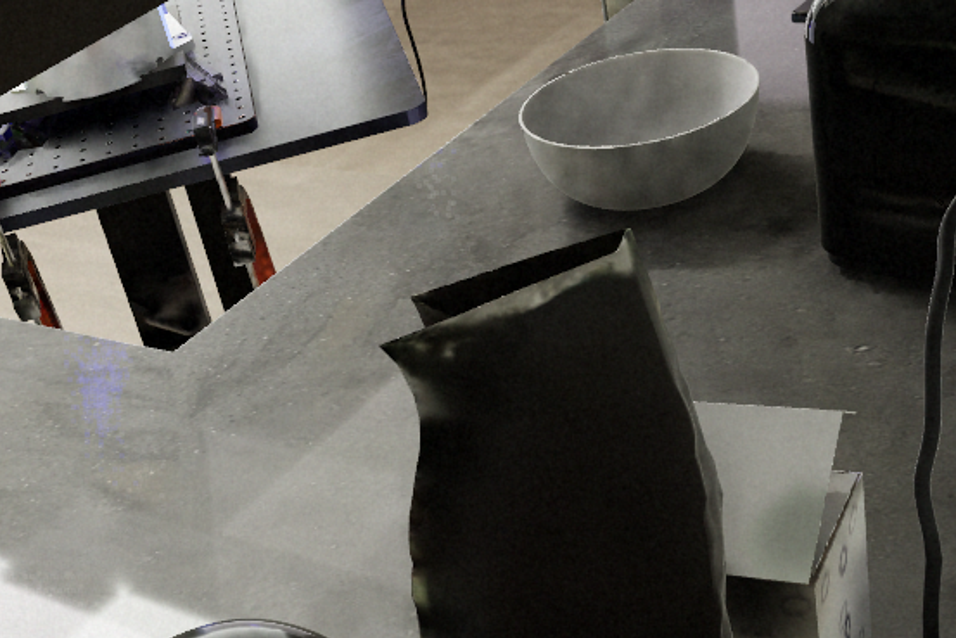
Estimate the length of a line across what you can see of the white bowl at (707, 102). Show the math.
Physical span ≈ 15.7 cm
Edges: (531, 153), (756, 107)
Span in pixels = √((756 - 531)² + (153 - 107)²) = 230 px
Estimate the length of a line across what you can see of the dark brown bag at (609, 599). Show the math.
Physical span ≈ 10.9 cm
Edges: (418, 624), (725, 584)
Span in pixels = √((725 - 418)² + (624 - 584)²) = 310 px
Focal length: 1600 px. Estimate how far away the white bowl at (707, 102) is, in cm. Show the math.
Distance from the camera = focal length · physical span / span in pixels = 1600 · 15.7 / 230 = 109.2 cm
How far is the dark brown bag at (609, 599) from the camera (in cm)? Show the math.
Distance from the camera = focal length · physical span / span in pixels = 1600 · 10.9 / 310 = 56.3 cm
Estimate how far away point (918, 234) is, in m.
0.952
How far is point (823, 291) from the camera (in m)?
0.996
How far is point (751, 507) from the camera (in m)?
0.578
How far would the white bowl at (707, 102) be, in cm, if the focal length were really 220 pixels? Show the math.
Distance from the camera = focal length · physical span / span in pixels = 220 · 15.7 / 230 = 15.0 cm
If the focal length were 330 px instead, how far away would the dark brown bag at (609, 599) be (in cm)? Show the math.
Distance from the camera = focal length · physical span / span in pixels = 330 · 10.9 / 310 = 11.6 cm
